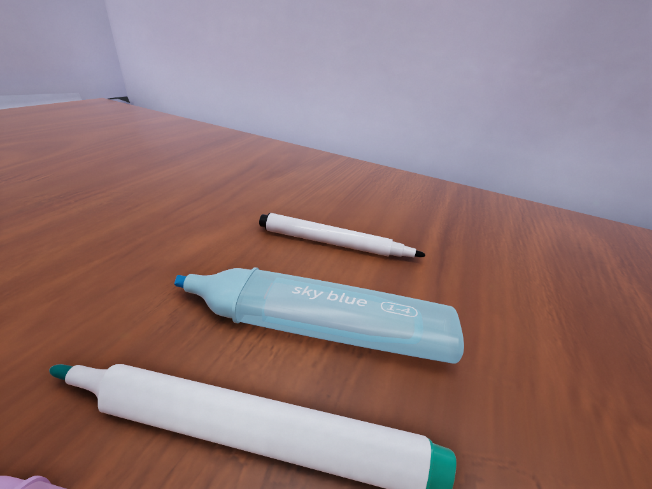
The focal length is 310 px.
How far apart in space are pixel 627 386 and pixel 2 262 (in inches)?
9.77

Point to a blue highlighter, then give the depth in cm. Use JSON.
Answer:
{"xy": [341, 321], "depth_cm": 10.6}

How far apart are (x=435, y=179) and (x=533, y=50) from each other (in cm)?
12.6

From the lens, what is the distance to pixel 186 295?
127 mm

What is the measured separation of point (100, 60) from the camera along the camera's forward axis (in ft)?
1.400

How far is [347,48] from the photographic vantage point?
30.9 centimetres

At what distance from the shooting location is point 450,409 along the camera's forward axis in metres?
0.097

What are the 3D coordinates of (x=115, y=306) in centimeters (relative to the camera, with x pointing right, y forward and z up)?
(-8.0, 11.9, -2.4)

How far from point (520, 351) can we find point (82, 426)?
14.3 centimetres

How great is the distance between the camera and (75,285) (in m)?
0.127

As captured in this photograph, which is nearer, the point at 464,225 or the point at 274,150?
the point at 464,225

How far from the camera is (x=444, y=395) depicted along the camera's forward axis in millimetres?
101

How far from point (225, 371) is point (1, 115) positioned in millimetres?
384

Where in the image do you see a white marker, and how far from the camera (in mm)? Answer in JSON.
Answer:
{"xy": [293, 437], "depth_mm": 77}

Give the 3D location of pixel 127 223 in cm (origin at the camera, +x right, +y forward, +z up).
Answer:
(-10.5, 16.7, 1.1)

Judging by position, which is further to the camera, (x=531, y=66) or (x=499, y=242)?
(x=531, y=66)

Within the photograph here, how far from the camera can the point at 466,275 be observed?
0.509ft

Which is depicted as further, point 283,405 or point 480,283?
point 480,283

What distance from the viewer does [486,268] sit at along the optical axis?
0.162 meters
